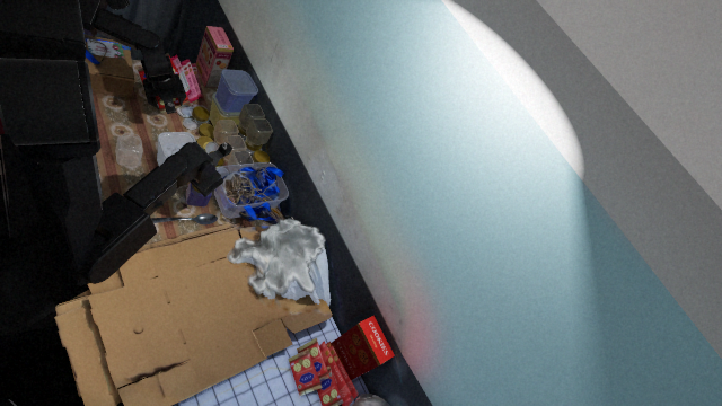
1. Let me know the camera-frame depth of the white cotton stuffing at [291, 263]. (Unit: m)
Estimated at 1.21 metres.
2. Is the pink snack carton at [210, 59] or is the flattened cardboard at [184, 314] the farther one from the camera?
The pink snack carton is the farther one.
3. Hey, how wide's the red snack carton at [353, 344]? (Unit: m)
Close to 0.12 metres.
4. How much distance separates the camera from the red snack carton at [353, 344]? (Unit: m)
Close to 1.16 metres.
